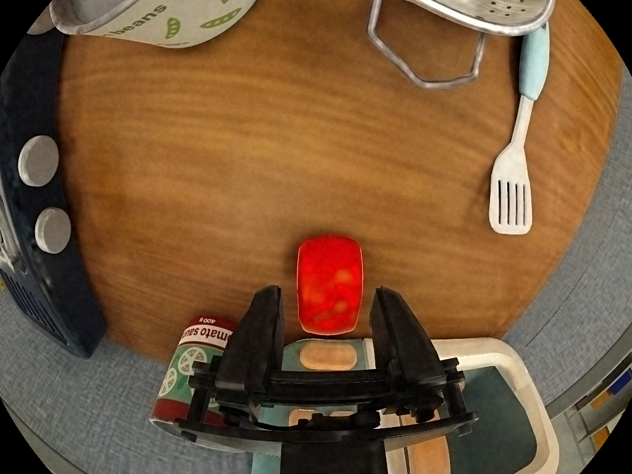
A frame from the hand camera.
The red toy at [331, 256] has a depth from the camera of 10 cm.
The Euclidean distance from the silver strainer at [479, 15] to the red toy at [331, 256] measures 12 cm.
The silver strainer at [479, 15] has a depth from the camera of 5 cm.
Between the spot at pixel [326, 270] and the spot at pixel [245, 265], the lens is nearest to the spot at pixel [326, 270].
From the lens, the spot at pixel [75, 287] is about 12 cm away.
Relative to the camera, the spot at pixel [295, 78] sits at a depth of 8 cm.
